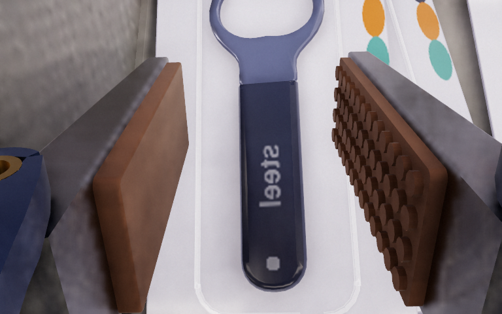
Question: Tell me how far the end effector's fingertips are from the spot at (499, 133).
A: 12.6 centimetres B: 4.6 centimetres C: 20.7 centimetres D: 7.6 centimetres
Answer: D

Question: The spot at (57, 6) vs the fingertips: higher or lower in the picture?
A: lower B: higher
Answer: B

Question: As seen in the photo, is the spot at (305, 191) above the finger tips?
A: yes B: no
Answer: B

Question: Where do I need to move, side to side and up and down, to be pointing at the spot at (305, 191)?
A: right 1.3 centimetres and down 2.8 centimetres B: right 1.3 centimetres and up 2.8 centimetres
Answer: A

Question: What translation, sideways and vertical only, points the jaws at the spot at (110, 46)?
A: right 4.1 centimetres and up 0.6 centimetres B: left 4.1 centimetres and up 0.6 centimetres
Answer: B

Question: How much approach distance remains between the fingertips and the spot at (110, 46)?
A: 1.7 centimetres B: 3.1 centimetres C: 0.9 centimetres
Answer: B

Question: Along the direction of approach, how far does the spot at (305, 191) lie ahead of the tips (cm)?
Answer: 0.9 centimetres.

